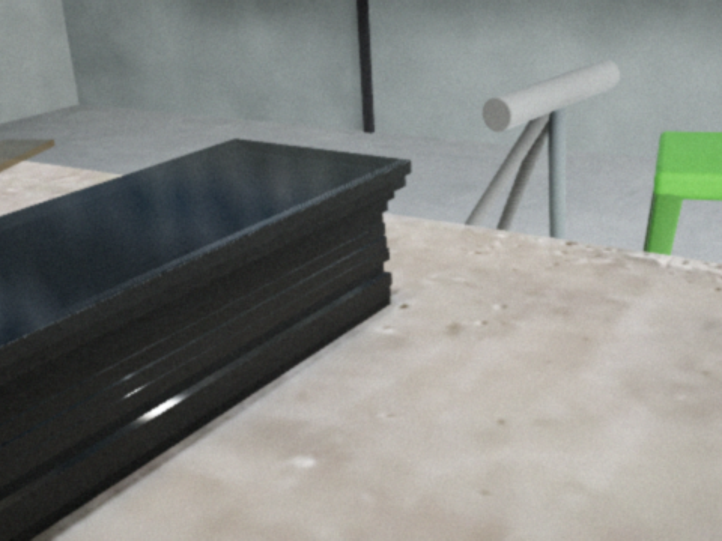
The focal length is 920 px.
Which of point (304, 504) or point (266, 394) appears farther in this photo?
point (266, 394)

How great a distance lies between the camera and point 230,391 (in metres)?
0.297

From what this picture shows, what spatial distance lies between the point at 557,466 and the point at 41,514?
14.1 centimetres

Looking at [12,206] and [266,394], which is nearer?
[266,394]

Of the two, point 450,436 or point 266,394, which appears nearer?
point 450,436

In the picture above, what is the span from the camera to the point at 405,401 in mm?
300

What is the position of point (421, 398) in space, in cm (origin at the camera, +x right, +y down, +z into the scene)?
(2.0, 4.2, 30.1)

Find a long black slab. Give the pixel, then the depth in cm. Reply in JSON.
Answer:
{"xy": [29, 277], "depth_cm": 25.1}

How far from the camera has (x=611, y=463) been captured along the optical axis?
26.1cm

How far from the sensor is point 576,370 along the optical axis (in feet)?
1.028

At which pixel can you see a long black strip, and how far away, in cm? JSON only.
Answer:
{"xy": [75, 379], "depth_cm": 24.6}

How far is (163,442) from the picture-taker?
278mm

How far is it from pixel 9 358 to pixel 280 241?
100 millimetres

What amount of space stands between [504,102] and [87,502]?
3.510 ft

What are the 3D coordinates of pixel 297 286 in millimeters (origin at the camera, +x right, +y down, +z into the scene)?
(-22, 5, 316)

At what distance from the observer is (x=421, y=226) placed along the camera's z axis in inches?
18.21

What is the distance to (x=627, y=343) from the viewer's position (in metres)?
0.330

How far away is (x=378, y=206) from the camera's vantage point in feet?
1.144
